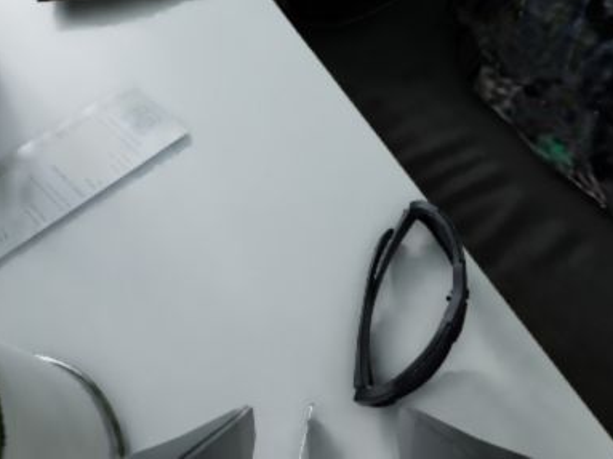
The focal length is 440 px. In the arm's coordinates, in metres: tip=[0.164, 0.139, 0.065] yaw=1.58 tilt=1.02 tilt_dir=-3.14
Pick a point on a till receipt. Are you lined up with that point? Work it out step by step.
Till receipt: pixel (88, 138)
Spot straight below the gripper: (322, 455)
Gap right in the picture ≈ -0.192 m
Gap up in the picture ≈ 0.226 m
Picture right, in the arm's axes = (cos(yaw), sin(yaw)) = (cos(1.58), sin(1.58)) = (-0.009, 1.000)
Picture up, in the arm's axes = (-sin(yaw), cos(yaw)) = (-1.000, -0.009)
Move = gap right × picture right + gap up × picture up = -0.192 × (-0.009, 1.000) + 0.226 × (-1.000, -0.009) = (-0.224, -0.194) m
Target = tip + move = (0.164, 0.139) + (-0.224, -0.194) = (-0.060, -0.055) m
Length of the move = √((-0.224)² + (-0.194)²) = 0.296 m
Lined up (within 0.02 m)? 0.296 ≥ 0.02, so no
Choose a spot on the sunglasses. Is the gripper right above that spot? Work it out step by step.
Sunglasses: pixel (455, 307)
Spot straight below the gripper: (322, 455)
Gap right in the picture ≈ 0.072 m
Gap up in the picture ≈ 0.068 m
Picture right, in the arm's axes = (cos(yaw), sin(yaw)) = (cos(1.58), sin(1.58)) = (-0.009, 1.000)
Picture up, in the arm's axes = (-sin(yaw), cos(yaw)) = (-1.000, -0.009)
Move = gap right × picture right + gap up × picture up = 0.072 × (-0.009, 1.000) + 0.068 × (-1.000, -0.009) = (-0.069, 0.071) m
Target = tip + move = (0.164, 0.139) + (-0.069, 0.071) = (0.095, 0.210) m
Length of the move = √((-0.069)² + 0.071²) = 0.099 m
Lined up (within 0.02 m)? 0.099 ≥ 0.02, so no
